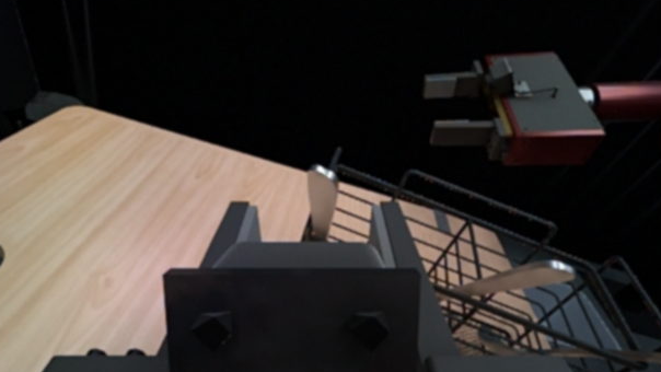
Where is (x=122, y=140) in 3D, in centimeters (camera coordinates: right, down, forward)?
(-25.1, -5.4, 40.6)

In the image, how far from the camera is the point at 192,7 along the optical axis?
1.019 meters

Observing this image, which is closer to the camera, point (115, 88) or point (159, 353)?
point (159, 353)

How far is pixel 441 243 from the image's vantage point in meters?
0.436

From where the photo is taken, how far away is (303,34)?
40.23 inches

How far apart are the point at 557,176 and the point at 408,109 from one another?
25.75 inches

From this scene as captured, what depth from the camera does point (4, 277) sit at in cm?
24.1

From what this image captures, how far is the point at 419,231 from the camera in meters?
0.442

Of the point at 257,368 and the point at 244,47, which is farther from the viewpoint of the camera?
the point at 244,47

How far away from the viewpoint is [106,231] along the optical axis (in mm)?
299

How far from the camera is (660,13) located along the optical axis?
0.985 metres

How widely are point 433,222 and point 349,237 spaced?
0.143m

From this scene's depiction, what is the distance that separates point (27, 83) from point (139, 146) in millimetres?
1115

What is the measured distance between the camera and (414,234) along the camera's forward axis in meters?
0.433

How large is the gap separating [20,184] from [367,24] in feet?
3.090

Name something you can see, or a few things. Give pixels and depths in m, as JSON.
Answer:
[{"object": "black wire cutlery basket", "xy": [464, 316], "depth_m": 0.197}]

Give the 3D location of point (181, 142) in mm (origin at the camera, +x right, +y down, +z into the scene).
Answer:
(-194, -55, 439)

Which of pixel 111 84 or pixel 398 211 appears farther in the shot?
pixel 111 84
